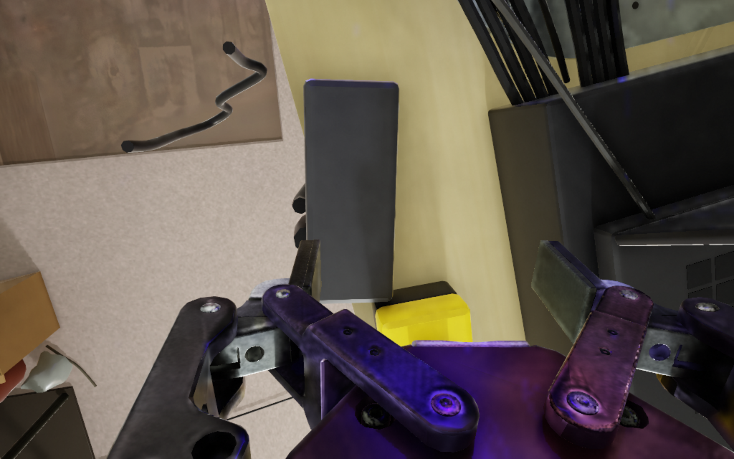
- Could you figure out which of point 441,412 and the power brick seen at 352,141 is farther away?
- the power brick seen at 352,141
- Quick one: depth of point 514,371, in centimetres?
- 8.9 centimetres
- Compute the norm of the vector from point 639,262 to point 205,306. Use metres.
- 0.246 metres
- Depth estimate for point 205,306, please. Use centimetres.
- 10.5 centimetres
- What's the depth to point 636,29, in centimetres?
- 30.3 centimetres
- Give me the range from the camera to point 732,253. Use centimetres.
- 24.5 centimetres
